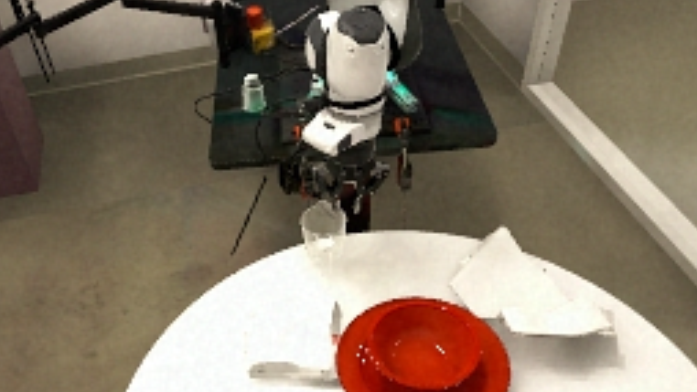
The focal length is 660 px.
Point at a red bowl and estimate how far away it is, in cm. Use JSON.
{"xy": [440, 360], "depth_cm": 102.8}
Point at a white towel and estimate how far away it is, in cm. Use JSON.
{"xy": [517, 280], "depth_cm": 111.0}
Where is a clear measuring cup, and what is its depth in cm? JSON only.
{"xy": [322, 226], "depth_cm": 124.6}
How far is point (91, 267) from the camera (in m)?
2.35
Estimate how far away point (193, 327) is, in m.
1.15
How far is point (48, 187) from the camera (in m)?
2.70
